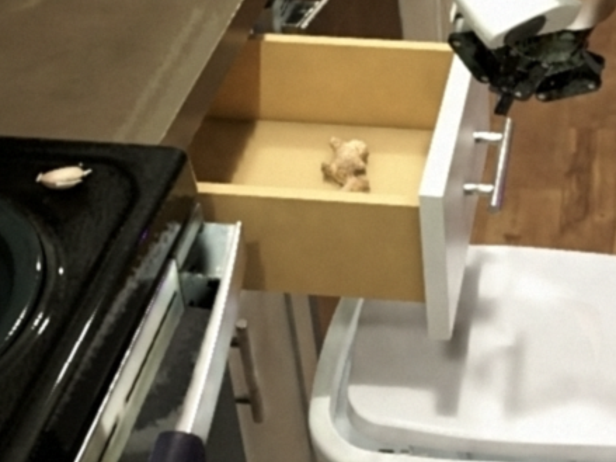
Operator: distance from camera to point 591,0 in inches?
Robot: 30.0 inches.
Operator: Compute the depth of point 466,243 in camera coordinates. Answer in inches.
Robot: 42.9 inches.
Operator: What is the distance between the camera and point 322,410 in inches?
Robot: 45.7 inches.
Operator: Camera distance of point 553,309 in inches?
Robot: 46.9 inches.
Operator: Please tell me whether point 489,159 or point 232,363 is farther from the camera.
Robot: Point 489,159.
Operator: What distance separates point 159,339 from the camera in inches?
Robot: 35.3 inches.
Operator: Roughly how far is point 489,159 from point 322,410 in the actual scene in inches?
Robot: 50.5 inches.
Operator: Let me check the distance from point 232,363 to point 553,309. Answer in inches.
Robot: 12.6 inches.
